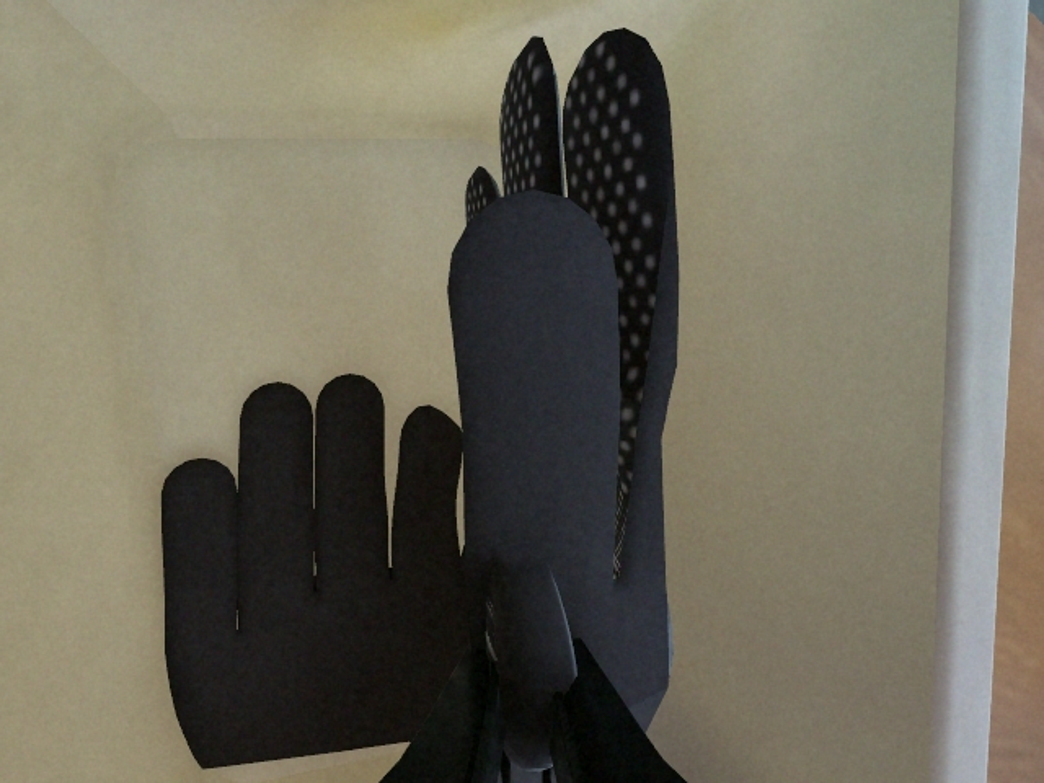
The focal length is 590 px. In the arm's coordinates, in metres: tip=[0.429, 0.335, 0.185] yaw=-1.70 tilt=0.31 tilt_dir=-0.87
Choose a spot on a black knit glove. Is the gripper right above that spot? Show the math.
Black knit glove: pixel (310, 679)
Spot straight below the gripper: (444, 481)
Error right in the image ≈ -0.048 m
Error up in the image ≈ -0.067 m
Image right, in the arm's axes = (cos(yaw), sin(yaw)) = (cos(-1.70), sin(-1.70)) = (-0.129, -0.992)
Image up, in the arm's axes = (-sin(yaw), cos(yaw)) = (0.992, -0.129)
Move = error right × image right + error up × image up = -0.048 × (-0.129, -0.992) + (-0.067) × (0.992, -0.129) = (-0.060, 0.056) m
Goal = tip + move = (0.429, 0.335) + (-0.060, 0.056) = (0.369, 0.391) m
Length of the move = √((-0.060)² + 0.056²) = 0.082 m
Lined up (within 0.02 m)? 0.082 ≥ 0.02, so no
